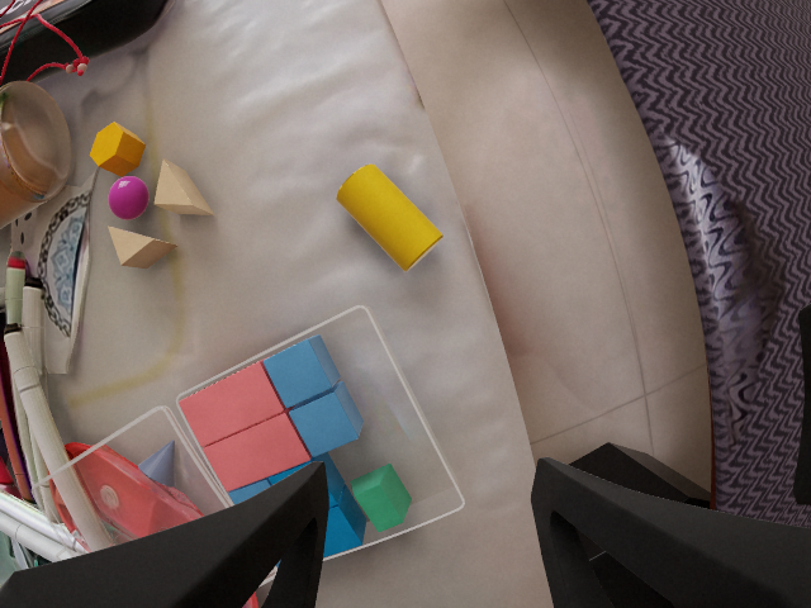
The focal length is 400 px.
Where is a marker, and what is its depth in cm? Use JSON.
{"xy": [34, 317], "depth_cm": 14.6}
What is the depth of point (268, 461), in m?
0.134
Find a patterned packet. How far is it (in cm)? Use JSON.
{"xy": [65, 221], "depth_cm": 15.4}
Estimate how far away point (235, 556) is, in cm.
4.0
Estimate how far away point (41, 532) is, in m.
0.135
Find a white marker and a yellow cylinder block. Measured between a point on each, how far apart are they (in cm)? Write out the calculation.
White marker: at (34, 397), depth ≈ 13.4 cm
Yellow cylinder block: at (387, 217), depth ≈ 13.7 cm
Gap across the image ≈ 19.2 cm
Depth gap = 13.7 - 13.4 = 0.3 cm
Distance = √(gap across the image² + depth gap²) = √(19.2² + 0.3²) = 19.2 cm
